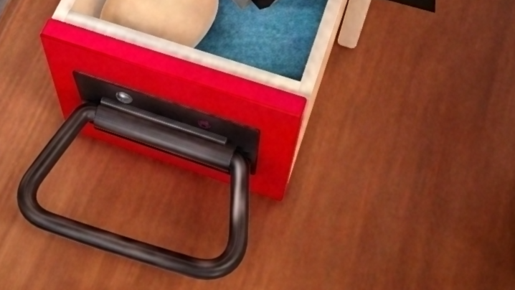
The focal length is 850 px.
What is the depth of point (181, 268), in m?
0.344
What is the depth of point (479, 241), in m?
0.392
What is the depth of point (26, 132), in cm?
42.2
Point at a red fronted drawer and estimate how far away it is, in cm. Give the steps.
Pixel: (101, 98)
Edges: (40, 37), (306, 126)
Size in the image = √((306 - 40)² + (126 - 37)²) = 280 px
Real size ≈ 11.4 cm
Distance = focal length · real size / size in the image = 850 · 11.4 / 280 = 34.6 cm
